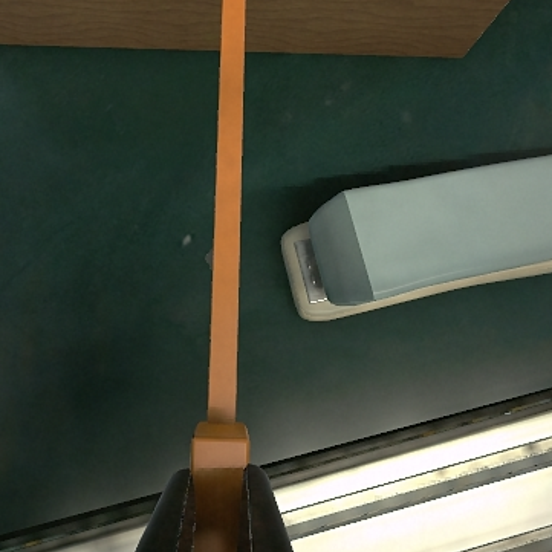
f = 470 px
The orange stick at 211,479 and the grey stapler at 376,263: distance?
79 millimetres
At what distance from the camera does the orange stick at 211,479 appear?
96 millimetres
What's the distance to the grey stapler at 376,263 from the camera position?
145 millimetres
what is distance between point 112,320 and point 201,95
110 millimetres
